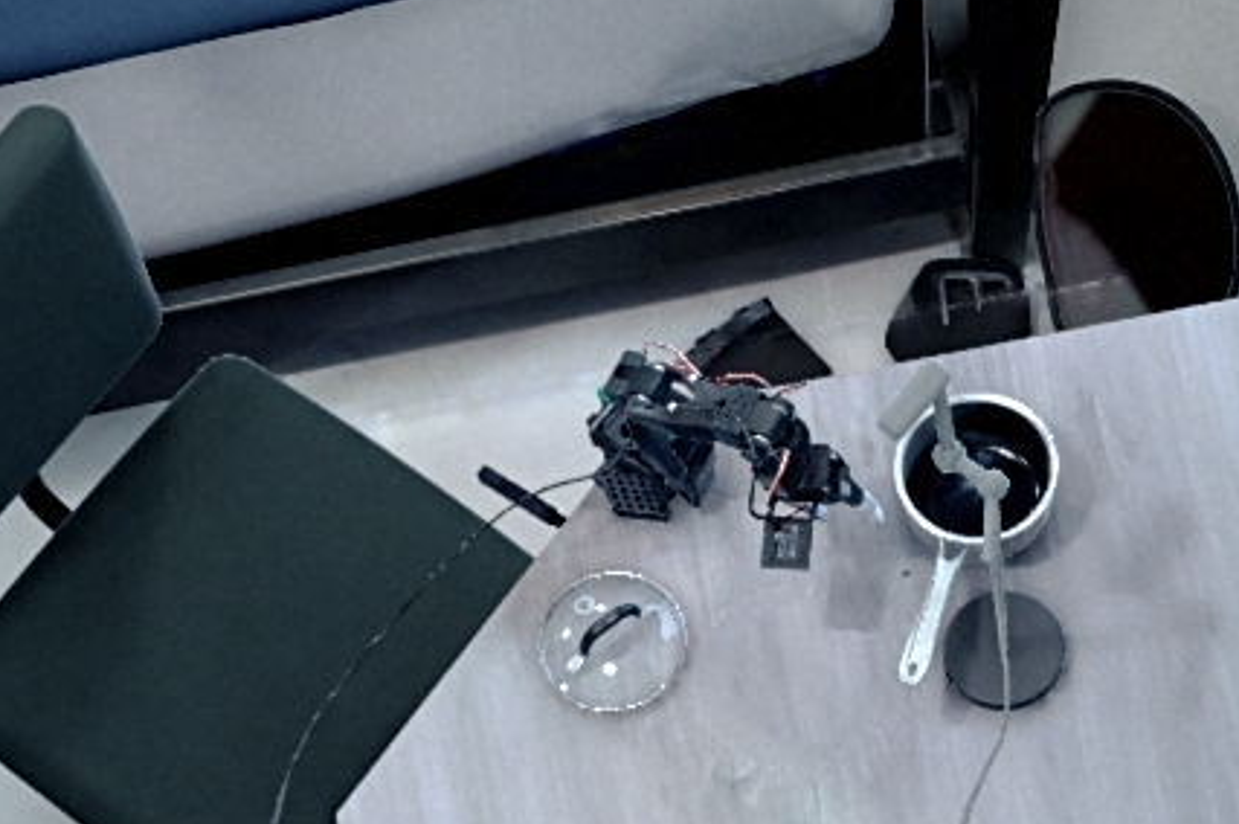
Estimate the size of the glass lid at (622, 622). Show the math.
Real size ≈ 14.6 cm
Opposite edges: (580, 707), (645, 577)
Apparent size = √((645 - 580)² + (707 - 577)²) = 145 px
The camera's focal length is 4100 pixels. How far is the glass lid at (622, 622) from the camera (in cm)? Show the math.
Depth = focal length · real size / apparent size = 4100 · 14.6 / 145 = 412.8 cm
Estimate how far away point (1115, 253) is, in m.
4.772
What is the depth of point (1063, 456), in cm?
401.6
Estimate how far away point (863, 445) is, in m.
4.038
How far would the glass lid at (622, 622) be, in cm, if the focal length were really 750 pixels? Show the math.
Depth = focal length · real size / apparent size = 750 · 14.6 / 145 = 75.5 cm
